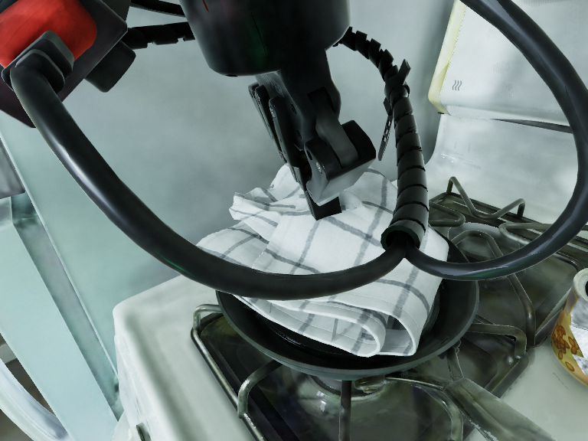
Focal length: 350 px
Operator: Hey, which is nearer the camera, the spot at (x=359, y=4) or the spot at (x=202, y=101)?
Robot: the spot at (x=202, y=101)
Operator: Please determine how far apart the grate at pixel (x=243, y=415) and the spot at (x=217, y=164) are.
Robot: approx. 10.3 inches
Operator: between the spot at (x=367, y=404) and the spot at (x=125, y=174) which is further from camera
Robot: the spot at (x=125, y=174)
Operator: Tell me the distance between the spot at (x=202, y=101) and the spot at (x=262, y=70).
Robot: approx. 9.5 inches
Operator: Work out how far the grate at pixel (x=243, y=415) is from the camera's viewpoint.
Robot: approx. 10.1 inches
Operator: Okay, how far behind the spot at (x=262, y=70) does the spot at (x=272, y=406) sit?
Robot: approx. 5.5 inches
Operator: What depth would a depth sensor at the camera report for the spot at (x=217, y=164)?
Robot: approx. 16.1 inches
